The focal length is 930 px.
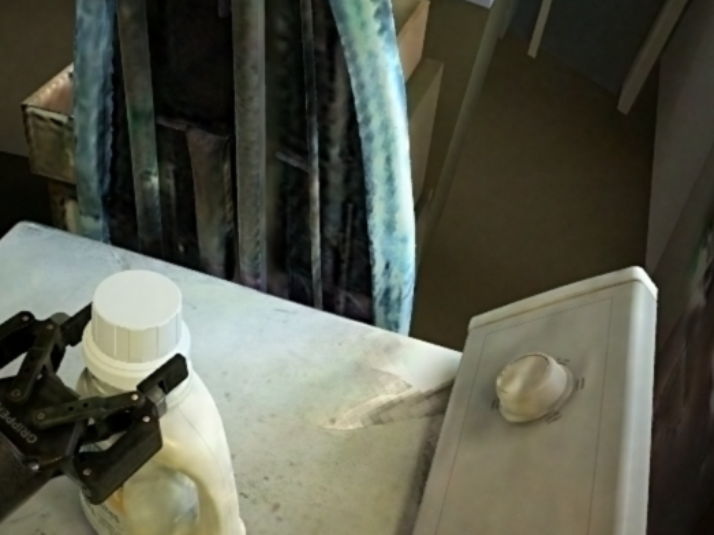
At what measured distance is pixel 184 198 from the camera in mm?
1025

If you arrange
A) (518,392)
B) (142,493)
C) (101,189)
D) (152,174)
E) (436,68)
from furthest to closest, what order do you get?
(436,68) → (101,189) → (152,174) → (518,392) → (142,493)

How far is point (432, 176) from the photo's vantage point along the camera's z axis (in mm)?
2122

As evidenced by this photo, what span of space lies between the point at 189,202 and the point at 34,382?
0.46m

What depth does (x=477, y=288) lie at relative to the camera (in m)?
2.53

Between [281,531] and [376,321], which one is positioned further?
[376,321]

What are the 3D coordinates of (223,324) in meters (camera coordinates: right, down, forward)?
(-0.135, 0.057, 0.933)

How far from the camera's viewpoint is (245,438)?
83.0cm

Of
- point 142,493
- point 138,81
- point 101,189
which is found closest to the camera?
point 142,493

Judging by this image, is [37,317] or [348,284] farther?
[348,284]

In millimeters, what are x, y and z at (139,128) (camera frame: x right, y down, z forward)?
(-218, -139, 927)

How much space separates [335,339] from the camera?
0.94 m

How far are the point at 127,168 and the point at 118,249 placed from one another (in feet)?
0.31

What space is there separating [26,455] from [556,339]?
0.45 meters

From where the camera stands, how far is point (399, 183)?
886 mm

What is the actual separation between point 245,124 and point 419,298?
1.64m

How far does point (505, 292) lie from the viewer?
2.54 metres

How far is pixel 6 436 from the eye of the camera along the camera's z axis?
56.1cm

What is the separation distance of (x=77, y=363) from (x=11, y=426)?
0.30 m

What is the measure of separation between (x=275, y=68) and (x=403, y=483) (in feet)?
1.30

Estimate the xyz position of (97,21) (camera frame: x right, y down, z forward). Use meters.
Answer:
(-0.247, -0.235, 0.879)

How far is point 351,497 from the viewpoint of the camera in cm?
79.8
